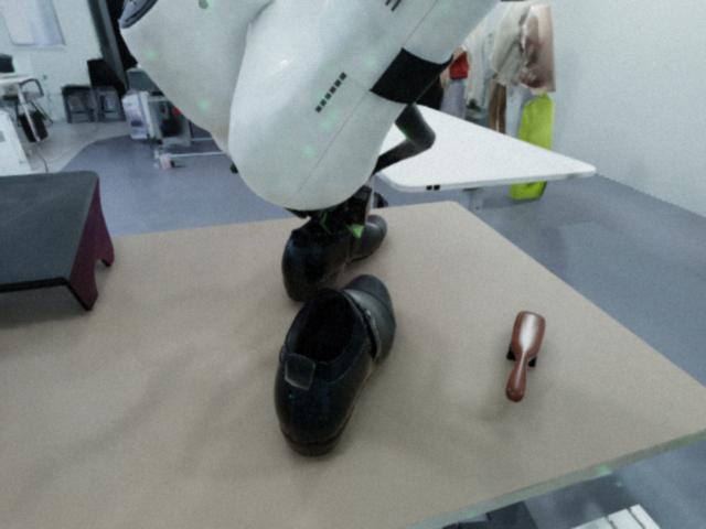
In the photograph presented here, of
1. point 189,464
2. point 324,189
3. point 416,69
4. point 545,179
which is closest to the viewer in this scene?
point 416,69

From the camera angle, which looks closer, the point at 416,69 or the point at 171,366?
the point at 416,69

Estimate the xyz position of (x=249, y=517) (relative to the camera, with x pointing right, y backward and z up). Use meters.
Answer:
(-0.082, -0.317, -0.200)

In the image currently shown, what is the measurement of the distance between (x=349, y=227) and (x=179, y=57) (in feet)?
0.970

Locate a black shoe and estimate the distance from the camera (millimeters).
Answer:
(345, 323), 501 millimeters

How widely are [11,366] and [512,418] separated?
0.546m

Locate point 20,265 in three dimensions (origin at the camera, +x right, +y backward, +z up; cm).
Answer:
(-41.7, -50.3, -0.1)

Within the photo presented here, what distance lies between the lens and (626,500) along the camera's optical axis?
1.211m

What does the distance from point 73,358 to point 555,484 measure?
0.519 m

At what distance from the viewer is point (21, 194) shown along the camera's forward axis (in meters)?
0.597

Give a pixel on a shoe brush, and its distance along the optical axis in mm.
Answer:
(521, 352), 440 mm

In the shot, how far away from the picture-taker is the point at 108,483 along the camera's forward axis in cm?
33.9

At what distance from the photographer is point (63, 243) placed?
0.535m

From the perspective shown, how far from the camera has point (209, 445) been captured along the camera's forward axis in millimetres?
370

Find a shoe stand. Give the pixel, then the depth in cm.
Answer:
[66, 230], 55.2 cm

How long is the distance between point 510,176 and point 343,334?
81.5 cm

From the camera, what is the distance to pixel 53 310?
0.539 m

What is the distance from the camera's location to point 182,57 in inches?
10.56

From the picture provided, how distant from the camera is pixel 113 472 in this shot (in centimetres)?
34.7

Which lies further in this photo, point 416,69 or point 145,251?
point 145,251
